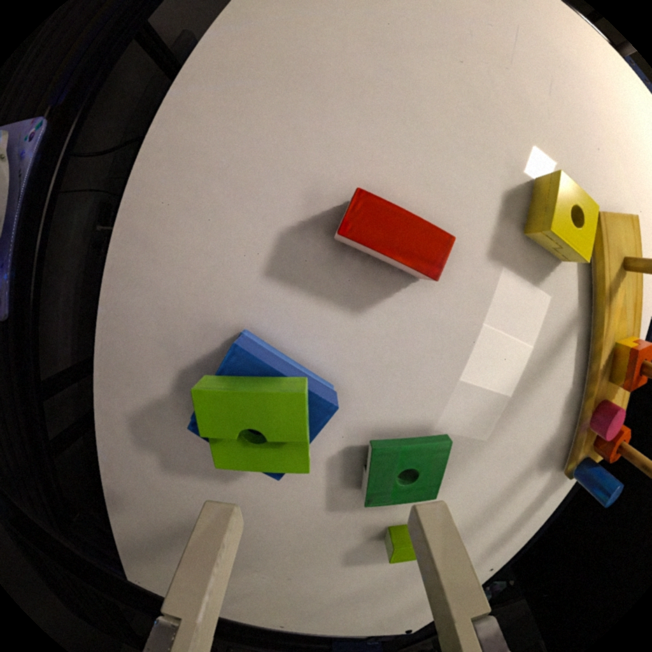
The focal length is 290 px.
Please tell me the depth of the orange block at 646,349 as seen from the camera. Give it in centimetres.

13.9 cm

Estimate depth: the dark green square block at 396,478. Give it in centimetres.

18.2 cm

Does the wooden stand at 621,279 lie beyond 8 cm of the camera? True or false?

true

